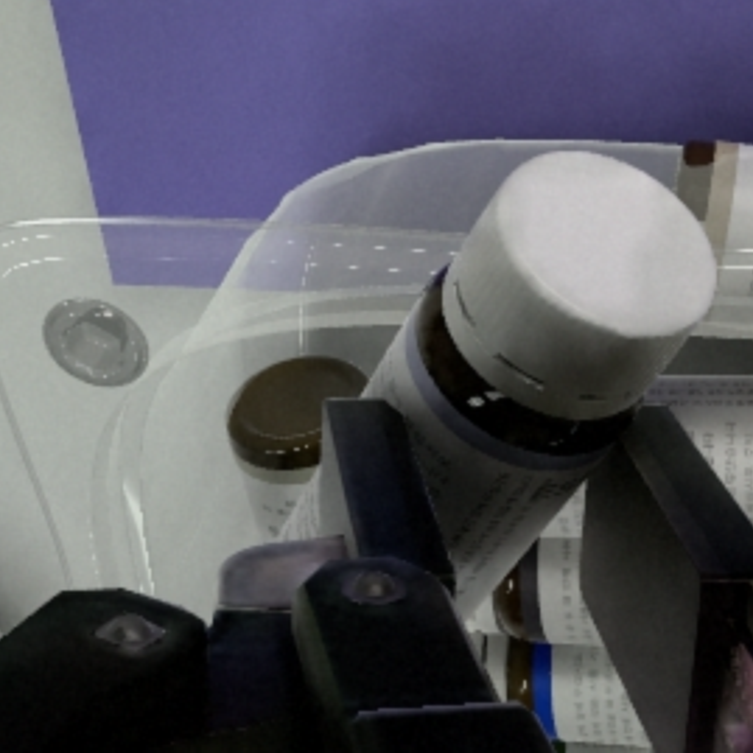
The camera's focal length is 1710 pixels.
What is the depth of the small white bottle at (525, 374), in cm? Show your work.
True size ≈ 2.3 cm
Edge pixels: (420, 297), (615, 441)
Apparent size = √((615 − 420)² + (441 − 297)²) = 242 px
Depth = focal length × true size ÷ apparent size = 1710 × 2.3 ÷ 242 = 16.3 cm
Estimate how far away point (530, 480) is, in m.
0.162
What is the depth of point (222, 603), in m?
0.137
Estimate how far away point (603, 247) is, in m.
0.151
